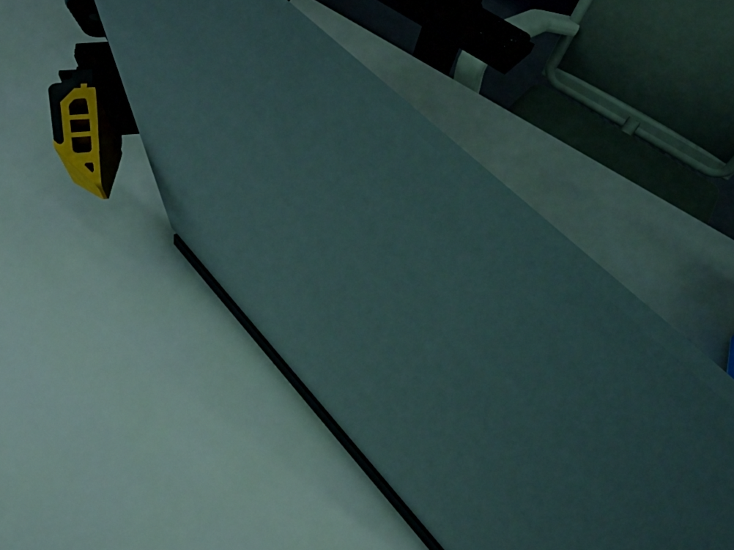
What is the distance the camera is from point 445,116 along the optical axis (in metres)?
0.627

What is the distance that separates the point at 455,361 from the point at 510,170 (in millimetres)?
432

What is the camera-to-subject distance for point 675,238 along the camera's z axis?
59.2cm

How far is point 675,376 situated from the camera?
0.125 metres

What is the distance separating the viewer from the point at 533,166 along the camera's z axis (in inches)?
24.00

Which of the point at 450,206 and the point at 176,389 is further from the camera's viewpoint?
the point at 176,389

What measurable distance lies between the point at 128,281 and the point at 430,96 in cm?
38.0

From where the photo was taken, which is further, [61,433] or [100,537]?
[61,433]

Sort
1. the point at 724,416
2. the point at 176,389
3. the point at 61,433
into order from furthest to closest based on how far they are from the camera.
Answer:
1. the point at 176,389
2. the point at 61,433
3. the point at 724,416

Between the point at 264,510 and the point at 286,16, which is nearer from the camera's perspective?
the point at 286,16

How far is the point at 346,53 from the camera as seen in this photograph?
0.161 meters

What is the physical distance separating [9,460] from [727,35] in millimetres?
1314

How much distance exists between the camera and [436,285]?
182mm

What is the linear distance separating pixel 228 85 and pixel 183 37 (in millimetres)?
29

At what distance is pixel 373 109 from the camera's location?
0.157 metres

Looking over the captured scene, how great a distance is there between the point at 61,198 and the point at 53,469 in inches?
8.02

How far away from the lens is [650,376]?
0.431 ft

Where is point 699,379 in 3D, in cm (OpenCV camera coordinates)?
(6.6, 2.1, 12.1)

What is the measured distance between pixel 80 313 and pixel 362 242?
0.850 ft

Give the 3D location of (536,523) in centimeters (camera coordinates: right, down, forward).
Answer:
(6.2, 9.0, 22.1)

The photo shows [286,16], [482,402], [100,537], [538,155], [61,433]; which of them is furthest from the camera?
[538,155]

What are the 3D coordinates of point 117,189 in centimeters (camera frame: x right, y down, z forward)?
(-18.9, -6.5, 45.8)

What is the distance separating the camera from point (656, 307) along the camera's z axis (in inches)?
20.60
